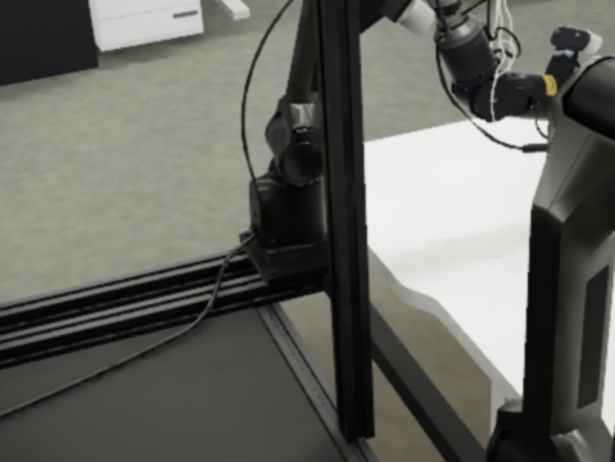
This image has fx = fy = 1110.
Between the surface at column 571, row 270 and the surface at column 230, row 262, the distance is 0.75 metres.
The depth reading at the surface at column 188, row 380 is 1.26 metres.
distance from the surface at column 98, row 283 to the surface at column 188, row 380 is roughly 0.22 metres
